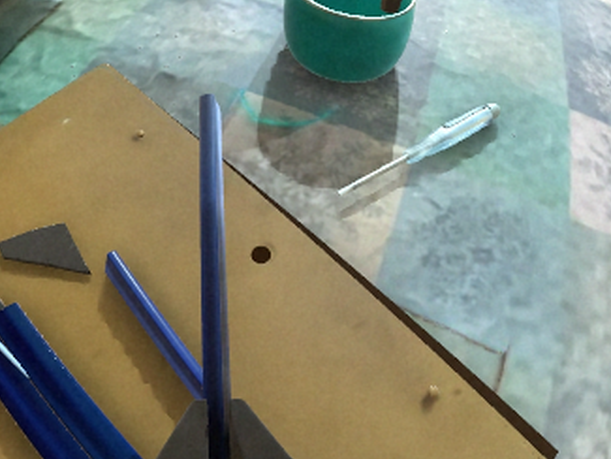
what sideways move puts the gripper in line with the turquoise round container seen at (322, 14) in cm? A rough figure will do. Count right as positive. +6
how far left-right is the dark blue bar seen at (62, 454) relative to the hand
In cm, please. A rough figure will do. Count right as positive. -5
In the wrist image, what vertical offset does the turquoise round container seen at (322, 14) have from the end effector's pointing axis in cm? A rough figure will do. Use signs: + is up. +9
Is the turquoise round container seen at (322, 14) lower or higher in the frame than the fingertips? higher
